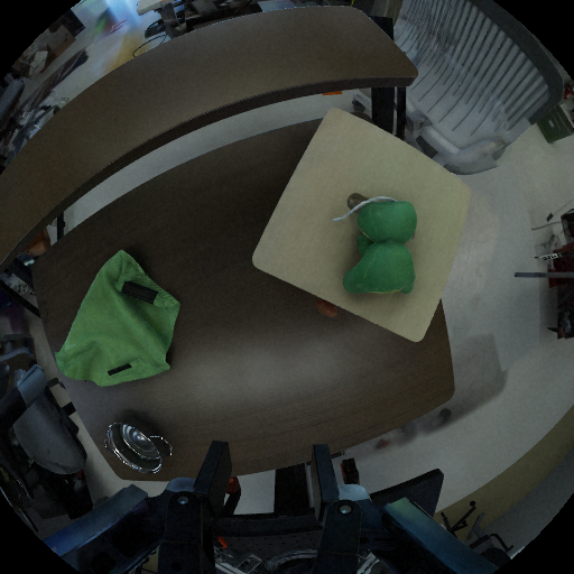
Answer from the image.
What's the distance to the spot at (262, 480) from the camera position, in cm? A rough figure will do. 104 cm
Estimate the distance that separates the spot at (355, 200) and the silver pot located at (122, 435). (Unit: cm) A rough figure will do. 49 cm
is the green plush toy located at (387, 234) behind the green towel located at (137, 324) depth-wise no
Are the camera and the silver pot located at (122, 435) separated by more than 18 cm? yes
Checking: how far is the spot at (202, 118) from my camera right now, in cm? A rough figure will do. 15 cm
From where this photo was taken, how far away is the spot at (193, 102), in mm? 143 mm
